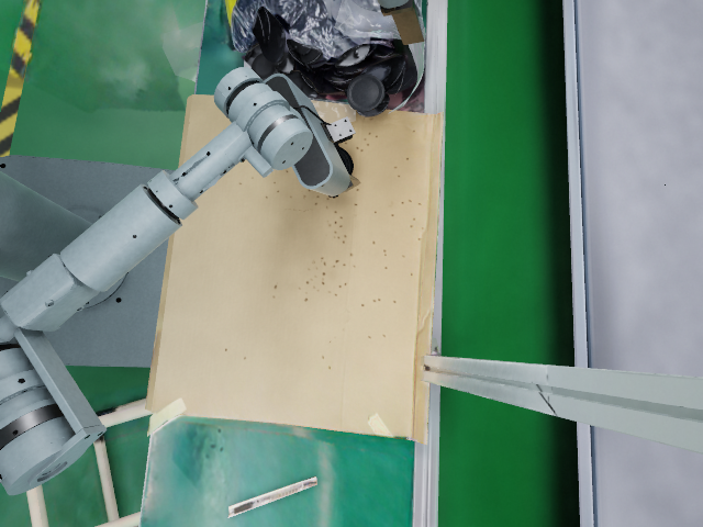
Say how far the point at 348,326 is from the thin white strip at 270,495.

The distance separating the point at 348,326 and the thin white strip at 270,495 is roughly 11.1 inches.

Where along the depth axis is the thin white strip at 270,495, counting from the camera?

The depth of the thin white strip at 270,495 is 27.7 inches.

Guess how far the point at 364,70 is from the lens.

The camera is separated from the point at 364,70 by 31.6 inches.

